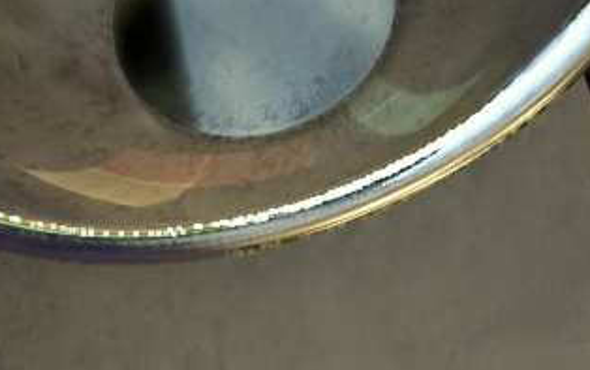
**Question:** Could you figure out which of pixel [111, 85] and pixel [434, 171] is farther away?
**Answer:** pixel [111, 85]

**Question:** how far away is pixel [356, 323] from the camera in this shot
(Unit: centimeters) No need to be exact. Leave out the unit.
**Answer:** 23

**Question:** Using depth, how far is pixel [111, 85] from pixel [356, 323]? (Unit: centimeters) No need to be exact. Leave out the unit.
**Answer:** 10

